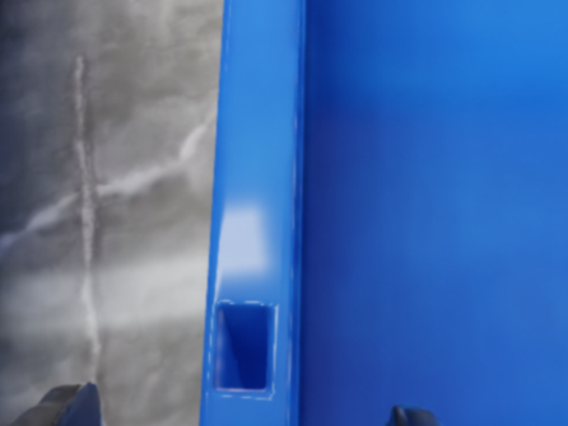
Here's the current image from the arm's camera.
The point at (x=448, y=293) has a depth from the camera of 25 cm.
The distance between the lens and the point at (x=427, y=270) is 26 cm.
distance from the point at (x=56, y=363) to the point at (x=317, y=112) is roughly 9 cm
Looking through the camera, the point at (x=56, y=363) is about 25 cm away.
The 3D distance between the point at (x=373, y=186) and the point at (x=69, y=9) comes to 10 cm.
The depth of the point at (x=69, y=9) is 29 cm.
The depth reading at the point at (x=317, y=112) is 27 cm.
